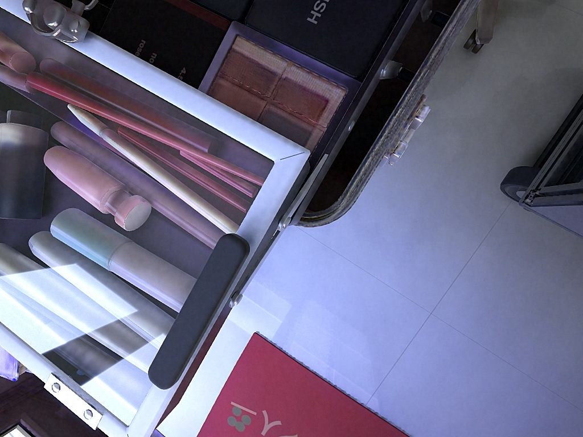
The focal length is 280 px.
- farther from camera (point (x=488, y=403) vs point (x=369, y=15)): Point (x=488, y=403)
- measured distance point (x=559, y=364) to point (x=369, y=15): 37.2 inches
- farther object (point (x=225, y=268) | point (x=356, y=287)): Point (x=356, y=287)
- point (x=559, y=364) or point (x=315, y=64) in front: Point (x=315, y=64)
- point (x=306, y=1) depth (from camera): 6.0 inches
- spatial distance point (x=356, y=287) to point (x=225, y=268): 28.7 inches
